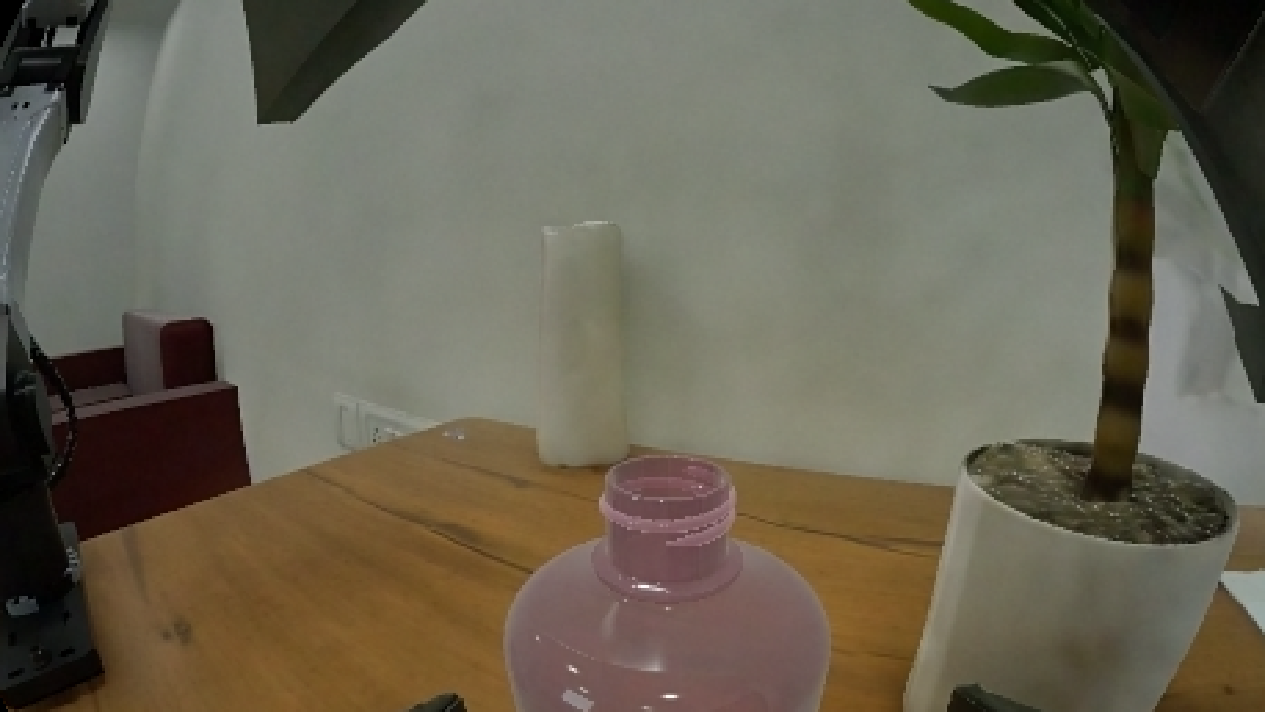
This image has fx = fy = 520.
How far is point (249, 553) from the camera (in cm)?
24.0
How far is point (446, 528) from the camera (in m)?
0.316
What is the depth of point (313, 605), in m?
0.209
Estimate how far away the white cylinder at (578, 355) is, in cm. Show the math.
Actual size ≈ 20.4 cm
Edge pixels: (574, 226), (583, 468)
Size in pixels = √((583 − 574)² + (468 − 226)²) = 242 px
Depth = focal length × actual size ÷ size in pixels = 520 × 20.4 ÷ 242 = 43.8 cm
